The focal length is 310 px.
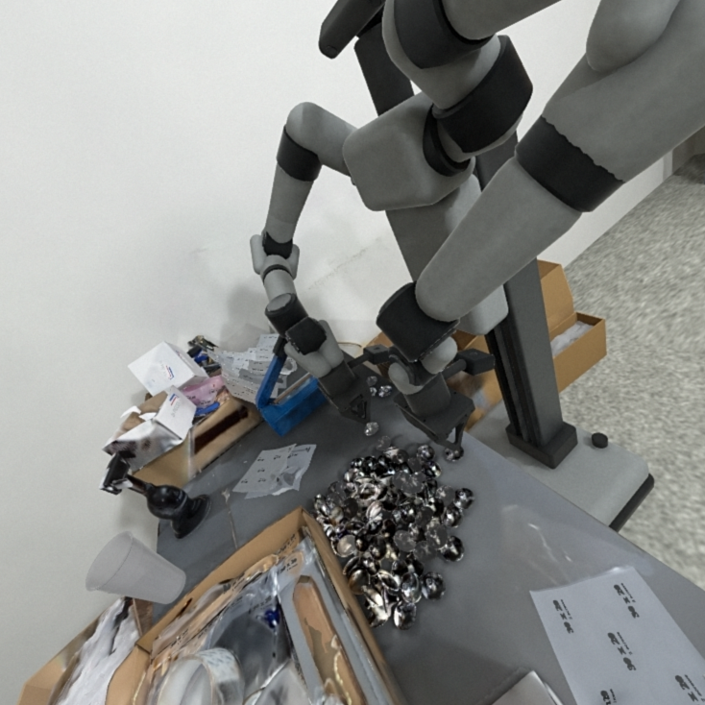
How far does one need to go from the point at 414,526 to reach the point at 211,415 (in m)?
0.545

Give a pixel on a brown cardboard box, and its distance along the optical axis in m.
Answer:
(244, 556), 0.485 m

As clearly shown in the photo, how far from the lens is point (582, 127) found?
15.8 centimetres

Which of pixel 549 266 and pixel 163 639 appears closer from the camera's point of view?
pixel 163 639

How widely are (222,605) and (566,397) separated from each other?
140.1 centimetres

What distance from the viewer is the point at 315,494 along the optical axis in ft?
1.890

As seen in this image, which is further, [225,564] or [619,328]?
[619,328]

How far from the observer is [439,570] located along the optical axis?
0.400 m

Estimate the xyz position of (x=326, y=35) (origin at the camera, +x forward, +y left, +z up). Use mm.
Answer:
(448, 38, 458)

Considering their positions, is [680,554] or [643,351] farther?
[643,351]

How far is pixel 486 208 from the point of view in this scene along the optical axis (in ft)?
0.680

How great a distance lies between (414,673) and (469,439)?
29.5 cm

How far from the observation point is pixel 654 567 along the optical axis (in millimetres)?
316

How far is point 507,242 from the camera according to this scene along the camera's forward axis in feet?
0.676

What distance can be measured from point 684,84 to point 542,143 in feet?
0.180

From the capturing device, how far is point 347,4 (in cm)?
39.1

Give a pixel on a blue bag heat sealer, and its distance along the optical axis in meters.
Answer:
(300, 400), 0.734 meters

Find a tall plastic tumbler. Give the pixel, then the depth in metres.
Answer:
[112,569], 0.522 metres

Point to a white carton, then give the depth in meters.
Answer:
(134, 433), 0.667 meters

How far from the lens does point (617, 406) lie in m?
1.198

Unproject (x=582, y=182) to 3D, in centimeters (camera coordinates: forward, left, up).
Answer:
(17.1, -12.6, 9.4)
